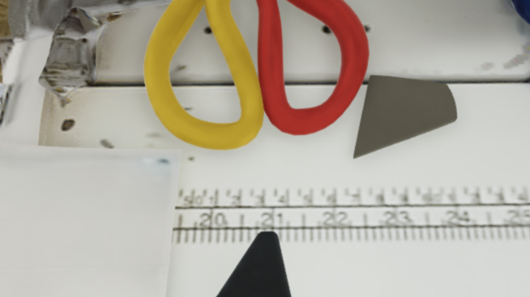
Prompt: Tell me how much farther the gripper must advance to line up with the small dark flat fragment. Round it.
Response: 0.09 metres

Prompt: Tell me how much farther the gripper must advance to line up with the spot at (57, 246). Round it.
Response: 0.04 metres

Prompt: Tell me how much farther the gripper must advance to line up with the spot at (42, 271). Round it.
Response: 0.03 metres

